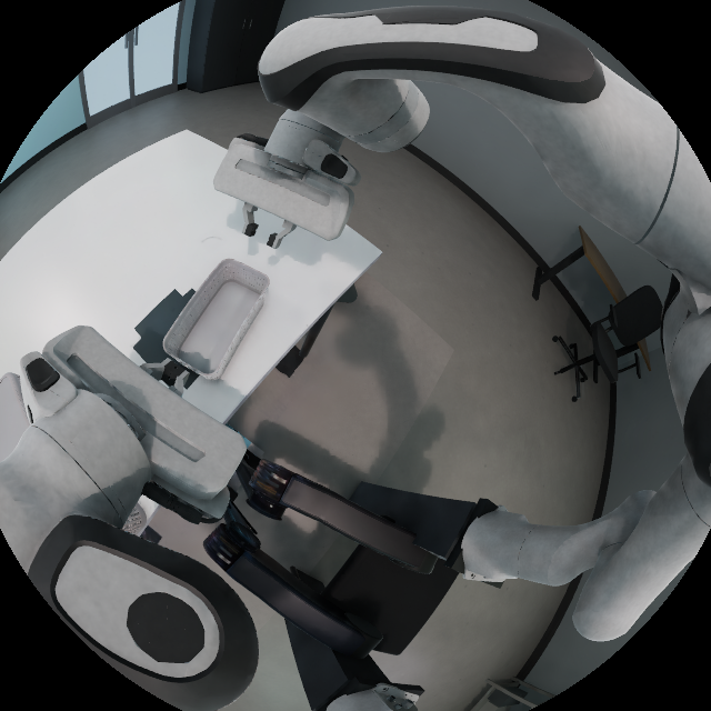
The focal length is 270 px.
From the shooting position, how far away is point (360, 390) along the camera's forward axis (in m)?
1.274

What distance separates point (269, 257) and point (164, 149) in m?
0.562

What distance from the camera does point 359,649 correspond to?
38.8cm

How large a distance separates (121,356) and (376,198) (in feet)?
6.840

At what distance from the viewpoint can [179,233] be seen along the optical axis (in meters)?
0.428

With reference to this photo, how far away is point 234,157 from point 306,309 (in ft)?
0.914

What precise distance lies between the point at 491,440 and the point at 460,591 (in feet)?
3.086

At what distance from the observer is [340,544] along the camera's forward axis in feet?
3.249

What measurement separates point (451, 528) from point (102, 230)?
1.013 m

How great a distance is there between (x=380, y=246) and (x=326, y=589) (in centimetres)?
176.3

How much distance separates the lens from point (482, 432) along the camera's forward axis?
1.439 meters

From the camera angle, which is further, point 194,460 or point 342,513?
point 342,513

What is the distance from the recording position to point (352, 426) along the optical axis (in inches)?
47.35

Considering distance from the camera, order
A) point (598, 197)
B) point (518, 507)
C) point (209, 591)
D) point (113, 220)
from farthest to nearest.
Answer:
1. point (518, 507)
2. point (113, 220)
3. point (598, 197)
4. point (209, 591)

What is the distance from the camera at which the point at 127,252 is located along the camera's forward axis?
37.6cm

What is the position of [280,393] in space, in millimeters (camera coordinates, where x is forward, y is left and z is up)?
(1142, 325, -166)

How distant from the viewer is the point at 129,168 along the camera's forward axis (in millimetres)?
430

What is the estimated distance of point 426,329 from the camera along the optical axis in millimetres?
1540

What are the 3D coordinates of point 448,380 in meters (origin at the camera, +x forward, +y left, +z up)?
(1.472, -0.523, -0.141)

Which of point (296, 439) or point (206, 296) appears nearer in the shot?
point (206, 296)

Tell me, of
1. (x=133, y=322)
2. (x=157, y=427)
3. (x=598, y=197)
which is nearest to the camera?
(x=598, y=197)

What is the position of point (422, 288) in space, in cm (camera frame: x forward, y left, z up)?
(164.8, -42.4, 42.4)

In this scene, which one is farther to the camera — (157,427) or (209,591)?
(157,427)
